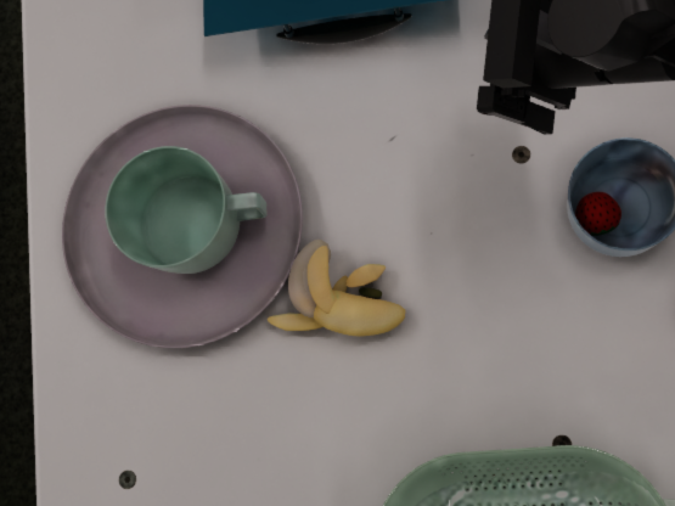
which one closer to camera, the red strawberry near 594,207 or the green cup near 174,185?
red strawberry
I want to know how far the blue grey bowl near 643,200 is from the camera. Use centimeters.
84.4
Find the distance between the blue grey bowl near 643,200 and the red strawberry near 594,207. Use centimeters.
7.0
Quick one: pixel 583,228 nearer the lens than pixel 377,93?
yes
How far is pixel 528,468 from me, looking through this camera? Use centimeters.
80.1
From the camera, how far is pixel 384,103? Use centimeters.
92.0
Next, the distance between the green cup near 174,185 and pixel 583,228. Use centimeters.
44.2
